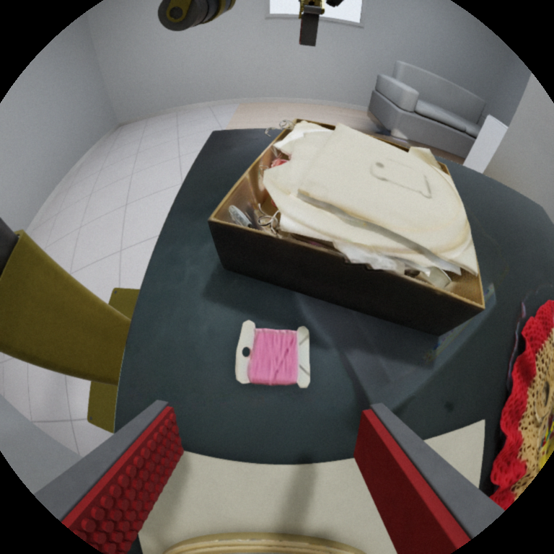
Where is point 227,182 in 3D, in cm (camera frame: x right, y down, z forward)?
(-4.9, -9.2, 20.5)

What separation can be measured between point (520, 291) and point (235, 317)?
0.297m

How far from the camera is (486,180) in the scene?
0.831 feet

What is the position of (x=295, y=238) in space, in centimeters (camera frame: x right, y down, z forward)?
(1.2, -2.5, 14.3)

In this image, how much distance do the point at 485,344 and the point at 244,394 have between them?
0.188 metres

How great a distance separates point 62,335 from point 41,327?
0.130ft

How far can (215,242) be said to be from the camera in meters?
0.127

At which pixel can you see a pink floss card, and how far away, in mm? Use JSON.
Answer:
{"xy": [279, 348], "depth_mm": 122}

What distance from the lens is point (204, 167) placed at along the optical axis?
22.1 centimetres

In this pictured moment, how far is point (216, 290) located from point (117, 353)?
1.101 feet

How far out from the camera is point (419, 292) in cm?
9.9

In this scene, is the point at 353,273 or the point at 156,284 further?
the point at 156,284

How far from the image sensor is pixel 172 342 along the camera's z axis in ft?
0.421

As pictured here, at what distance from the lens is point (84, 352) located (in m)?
0.240

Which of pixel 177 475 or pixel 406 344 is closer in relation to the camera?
pixel 177 475

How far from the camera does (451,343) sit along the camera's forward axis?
0.125 metres

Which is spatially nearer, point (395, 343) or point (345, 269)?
point (345, 269)

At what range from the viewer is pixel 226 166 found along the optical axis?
8.65 inches
